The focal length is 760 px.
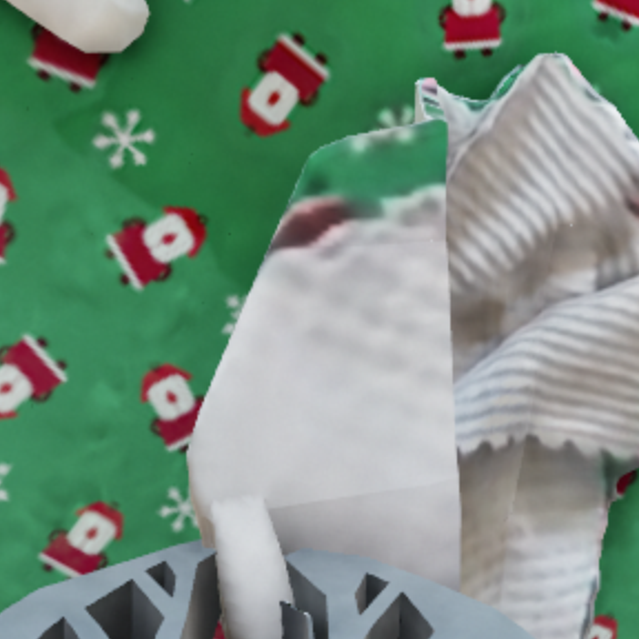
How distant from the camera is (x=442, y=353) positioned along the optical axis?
0.118 m

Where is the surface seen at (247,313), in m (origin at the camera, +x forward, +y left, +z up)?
(0.110, 0.011, 0.001)

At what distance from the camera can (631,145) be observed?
0.177 metres

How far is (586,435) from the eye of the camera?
194mm

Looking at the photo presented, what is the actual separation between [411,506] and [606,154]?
102 millimetres

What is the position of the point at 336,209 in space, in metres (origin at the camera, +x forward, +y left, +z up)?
(0.111, -0.002, 0.016)

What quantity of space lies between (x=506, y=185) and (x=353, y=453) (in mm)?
79

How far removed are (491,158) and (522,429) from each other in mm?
67

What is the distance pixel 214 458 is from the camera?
108 mm

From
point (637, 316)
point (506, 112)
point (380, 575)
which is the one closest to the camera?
point (380, 575)

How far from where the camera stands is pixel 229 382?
0.109 m

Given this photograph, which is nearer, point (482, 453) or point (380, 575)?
point (380, 575)

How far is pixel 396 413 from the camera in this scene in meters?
0.116

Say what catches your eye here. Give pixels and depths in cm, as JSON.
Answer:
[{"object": "beige ribbed garment", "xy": [502, 234], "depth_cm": 16.6}]

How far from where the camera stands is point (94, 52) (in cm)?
15.1

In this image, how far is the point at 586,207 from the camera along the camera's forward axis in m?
0.177

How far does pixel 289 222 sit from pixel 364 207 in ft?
0.038

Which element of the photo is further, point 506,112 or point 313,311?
point 506,112
